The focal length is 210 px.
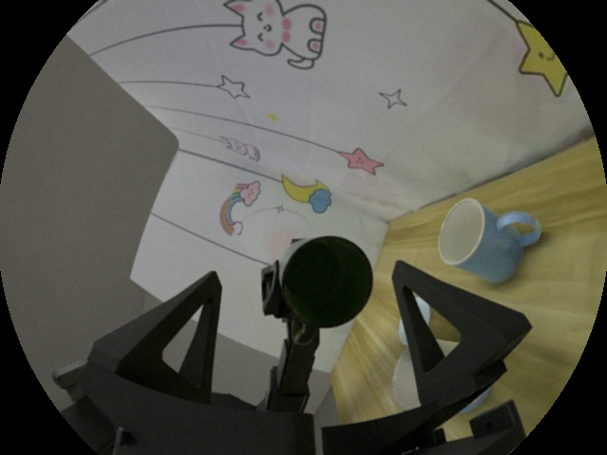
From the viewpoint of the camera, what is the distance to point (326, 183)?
616mm

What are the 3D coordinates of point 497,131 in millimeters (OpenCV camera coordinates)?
(241, -119, 163)

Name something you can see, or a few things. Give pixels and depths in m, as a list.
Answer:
- black mug [326, 286]: 0.260 m
- blue mug [482, 252]: 0.158 m

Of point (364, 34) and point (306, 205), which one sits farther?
point (306, 205)

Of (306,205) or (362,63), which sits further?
(306,205)

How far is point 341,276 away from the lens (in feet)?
0.820

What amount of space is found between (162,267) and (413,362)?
86.8 cm

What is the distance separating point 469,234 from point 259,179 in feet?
2.204

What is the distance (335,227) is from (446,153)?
0.466m

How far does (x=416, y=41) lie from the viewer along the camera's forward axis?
13.0cm

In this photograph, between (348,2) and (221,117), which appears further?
(221,117)

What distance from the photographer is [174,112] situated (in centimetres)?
47.9

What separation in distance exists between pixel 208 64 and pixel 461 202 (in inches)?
16.83

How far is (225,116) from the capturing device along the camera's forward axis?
43.9cm

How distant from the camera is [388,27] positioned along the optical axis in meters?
0.130

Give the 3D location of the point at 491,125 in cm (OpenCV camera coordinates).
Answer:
(23.0, -12.4, 16.3)

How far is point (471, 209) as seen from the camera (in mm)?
202

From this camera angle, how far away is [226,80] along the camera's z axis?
0.939 ft
